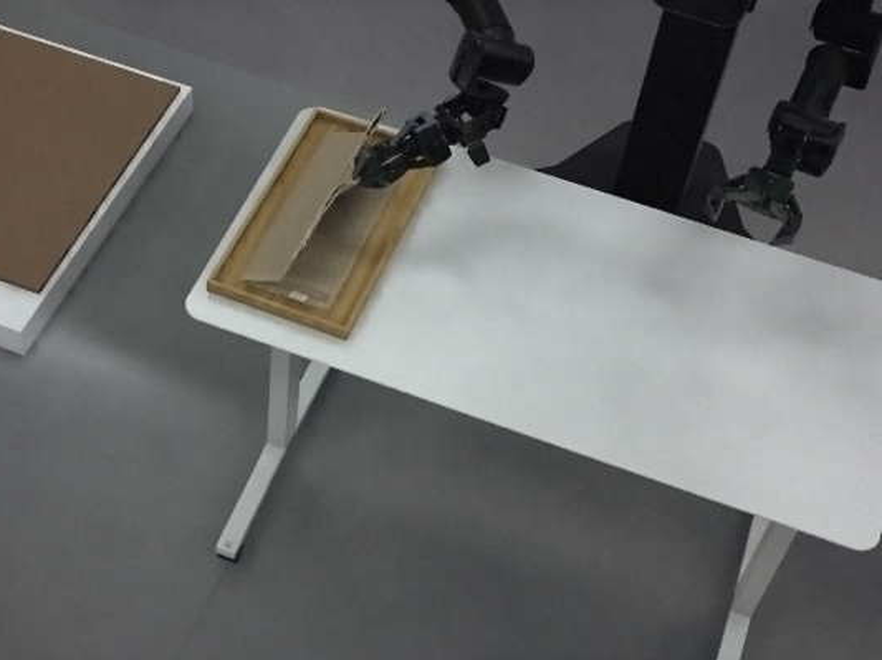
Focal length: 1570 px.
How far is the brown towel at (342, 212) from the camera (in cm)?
295.0
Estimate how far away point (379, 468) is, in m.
3.431
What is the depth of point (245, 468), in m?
3.408
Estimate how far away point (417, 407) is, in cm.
354.0
